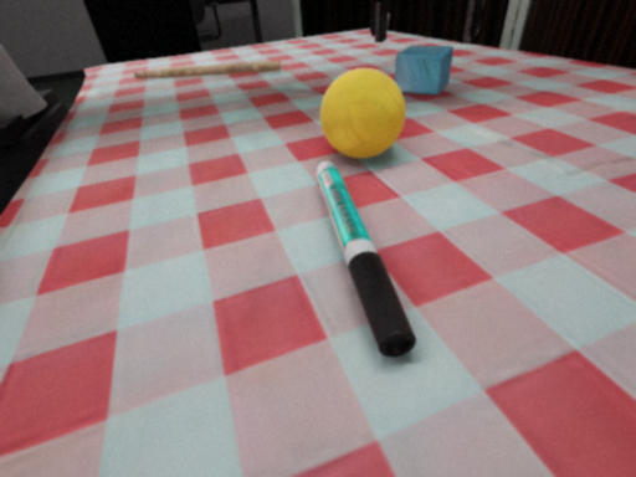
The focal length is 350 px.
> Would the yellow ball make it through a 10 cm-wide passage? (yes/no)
Yes
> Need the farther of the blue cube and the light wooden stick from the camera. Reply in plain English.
The light wooden stick is the more distant one.
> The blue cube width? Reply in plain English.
I'd say 6.2 cm.
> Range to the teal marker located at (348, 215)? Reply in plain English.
It's roughly 18.0 cm from the lens.
